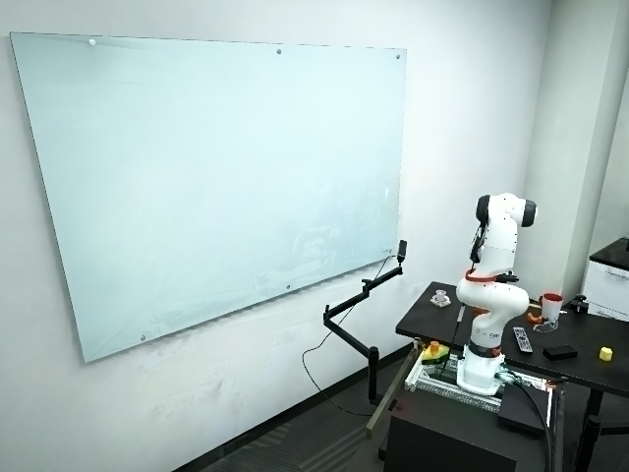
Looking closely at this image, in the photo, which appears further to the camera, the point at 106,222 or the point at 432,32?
the point at 432,32

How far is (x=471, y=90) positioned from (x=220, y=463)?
2747mm

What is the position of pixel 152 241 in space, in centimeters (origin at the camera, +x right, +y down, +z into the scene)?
(-67.1, 2.2, 179.6)

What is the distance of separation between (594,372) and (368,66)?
1.739 meters

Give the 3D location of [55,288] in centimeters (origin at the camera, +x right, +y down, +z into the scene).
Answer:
(-98.6, 20.0, 164.7)

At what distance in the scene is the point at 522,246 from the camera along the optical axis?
3.780 metres

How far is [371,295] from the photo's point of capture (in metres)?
2.803

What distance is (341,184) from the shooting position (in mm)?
2350

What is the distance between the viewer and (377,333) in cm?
295.6

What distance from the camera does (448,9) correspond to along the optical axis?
254.0 cm

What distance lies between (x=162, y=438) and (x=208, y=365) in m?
0.405

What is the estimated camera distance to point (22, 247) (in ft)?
5.067

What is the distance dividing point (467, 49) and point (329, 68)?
1.155 meters

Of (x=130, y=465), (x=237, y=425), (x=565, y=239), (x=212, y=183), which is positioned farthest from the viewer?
(x=565, y=239)

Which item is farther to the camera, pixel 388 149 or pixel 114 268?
pixel 388 149

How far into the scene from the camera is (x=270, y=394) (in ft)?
8.169

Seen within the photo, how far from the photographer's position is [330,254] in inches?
96.02
